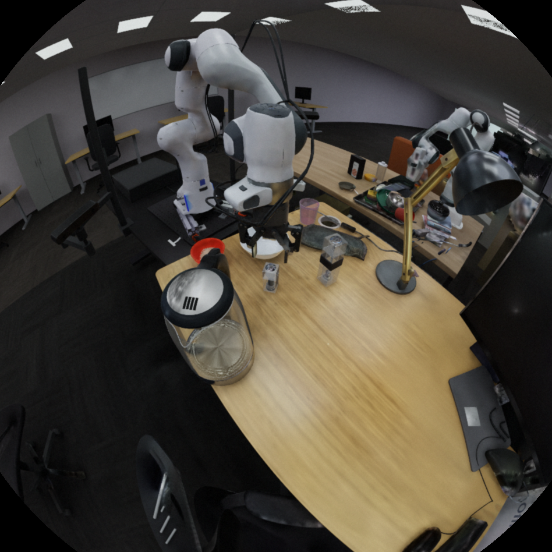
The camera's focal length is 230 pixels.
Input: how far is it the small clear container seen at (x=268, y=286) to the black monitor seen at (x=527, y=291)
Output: 624 mm
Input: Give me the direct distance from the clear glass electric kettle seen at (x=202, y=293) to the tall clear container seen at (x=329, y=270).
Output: 378 mm
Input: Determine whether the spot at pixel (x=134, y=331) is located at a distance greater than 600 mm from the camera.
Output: yes
